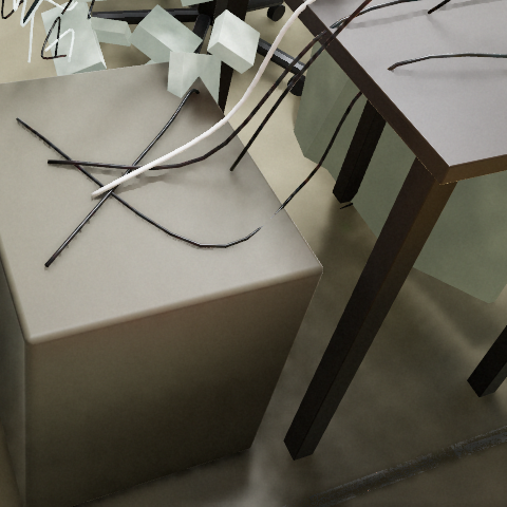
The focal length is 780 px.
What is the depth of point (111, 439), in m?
1.127
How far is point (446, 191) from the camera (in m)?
0.908
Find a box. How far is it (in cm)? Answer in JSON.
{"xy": [133, 346], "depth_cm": 97.0}
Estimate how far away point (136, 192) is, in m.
1.073
